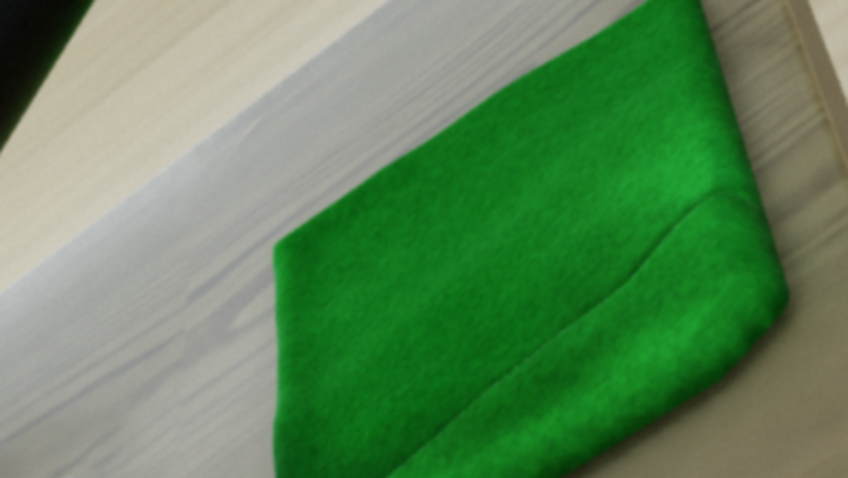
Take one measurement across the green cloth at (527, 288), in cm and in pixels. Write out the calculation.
Actual span ≈ 16.2 cm
Edges: (273, 456), (744, 146)
Apparent span = √((744 − 273)² + (456 − 146)²) = 564 px
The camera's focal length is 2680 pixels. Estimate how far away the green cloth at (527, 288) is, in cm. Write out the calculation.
Distance from the camera = focal length × actual span / apparent span = 2680 × 16.2 / 564 = 77.0 cm
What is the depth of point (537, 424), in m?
0.69
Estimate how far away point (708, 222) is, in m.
0.70
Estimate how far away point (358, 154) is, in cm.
91.4
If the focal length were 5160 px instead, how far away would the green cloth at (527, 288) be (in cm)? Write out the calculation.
Distance from the camera = focal length × actual span / apparent span = 5160 × 16.2 / 564 = 148.2 cm
